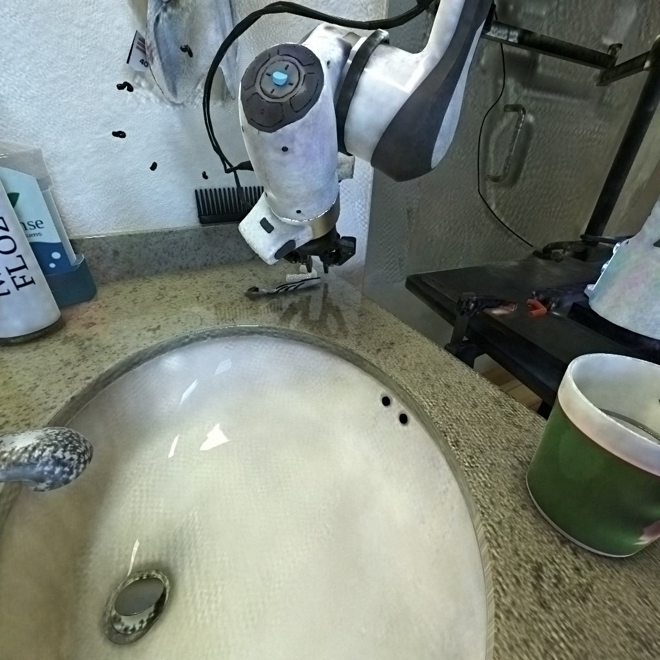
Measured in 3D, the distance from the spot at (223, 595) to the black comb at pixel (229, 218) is 56 centimeters.
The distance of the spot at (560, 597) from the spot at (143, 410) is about 44 centimeters.
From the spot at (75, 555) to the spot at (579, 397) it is 45 centimeters.
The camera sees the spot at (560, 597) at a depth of 20 centimeters.
